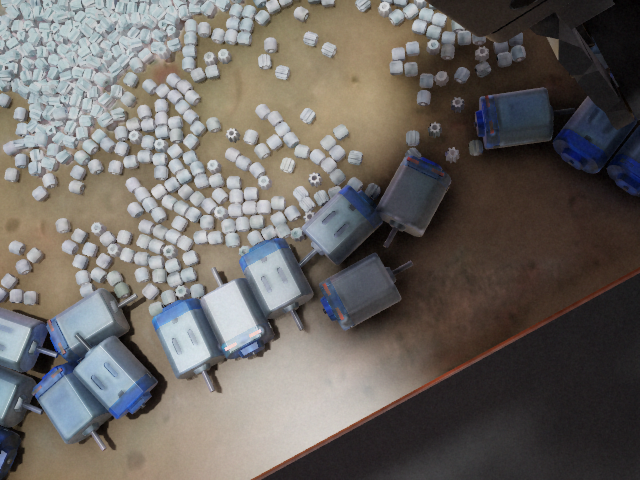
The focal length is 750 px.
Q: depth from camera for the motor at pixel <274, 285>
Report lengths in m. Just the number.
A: 0.271
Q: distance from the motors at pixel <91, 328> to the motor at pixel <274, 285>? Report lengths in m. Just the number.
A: 0.070
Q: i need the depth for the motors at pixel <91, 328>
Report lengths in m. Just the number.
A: 0.277
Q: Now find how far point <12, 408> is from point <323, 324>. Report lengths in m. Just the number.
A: 0.119
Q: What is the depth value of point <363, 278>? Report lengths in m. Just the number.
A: 0.266
